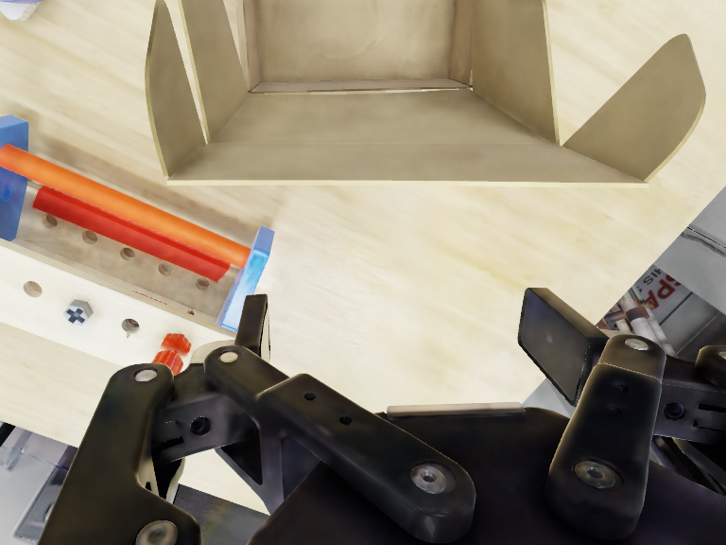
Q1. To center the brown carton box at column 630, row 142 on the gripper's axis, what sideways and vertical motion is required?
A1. Right: 9.8 centimeters, up: 5.2 centimeters.

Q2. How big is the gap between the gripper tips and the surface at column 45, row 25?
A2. 40.3 centimeters.

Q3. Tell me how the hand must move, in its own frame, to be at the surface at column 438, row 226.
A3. Right: 10.6 centimeters, down: 6.0 centimeters, forward: 29.8 centimeters.

